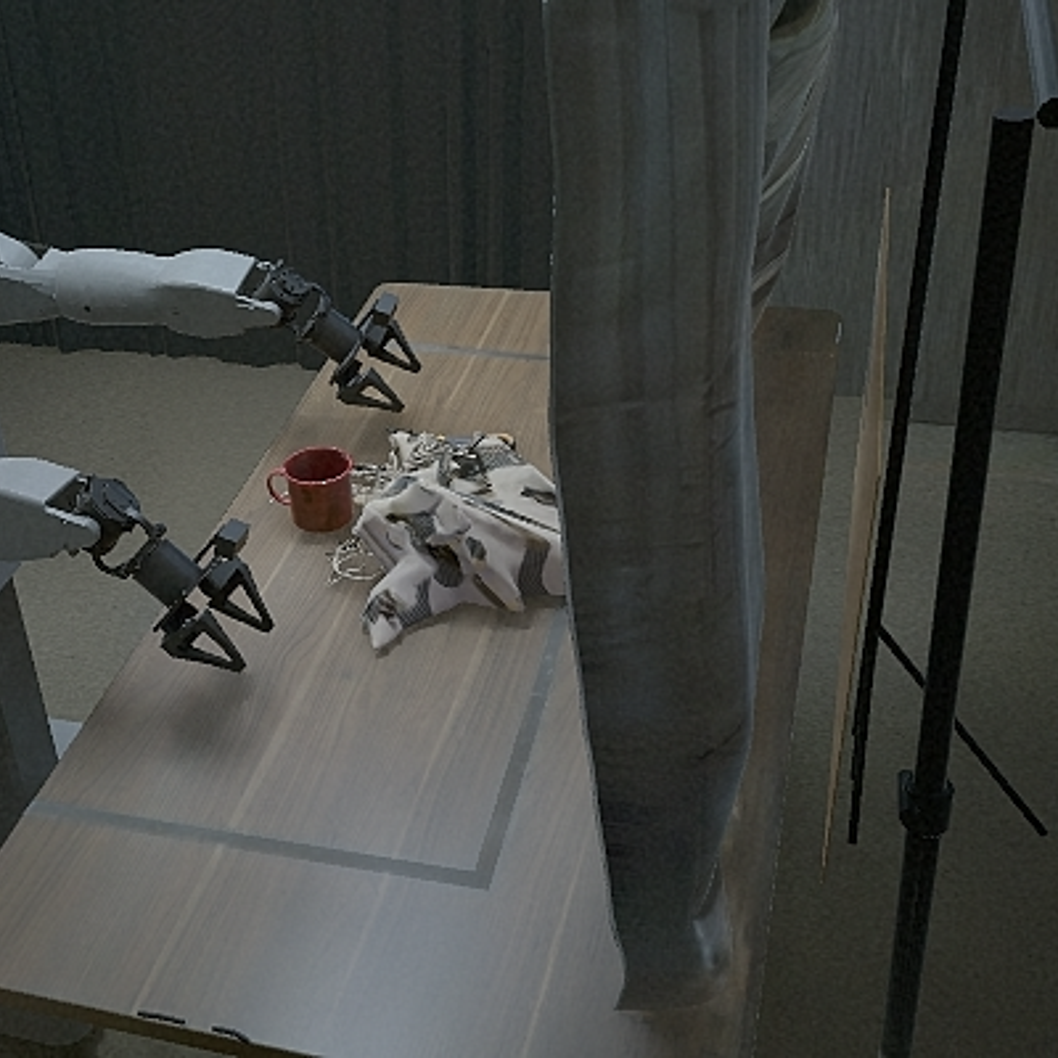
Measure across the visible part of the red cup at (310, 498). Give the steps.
Physical span ≈ 11.2 cm
Edge pixels: (310, 447), (310, 531)
Span in the image = 531 - 447 = 84 px
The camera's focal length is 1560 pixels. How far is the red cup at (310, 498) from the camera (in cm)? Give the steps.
Depth = focal length · physical span / span in the image = 1560 · 11.2 / 84 = 208.0 cm
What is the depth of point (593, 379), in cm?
96.9
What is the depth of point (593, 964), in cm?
139.0
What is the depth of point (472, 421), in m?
2.192
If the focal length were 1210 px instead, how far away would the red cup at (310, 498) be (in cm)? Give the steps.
Depth = focal length · physical span / span in the image = 1210 · 11.2 / 84 = 161.3 cm
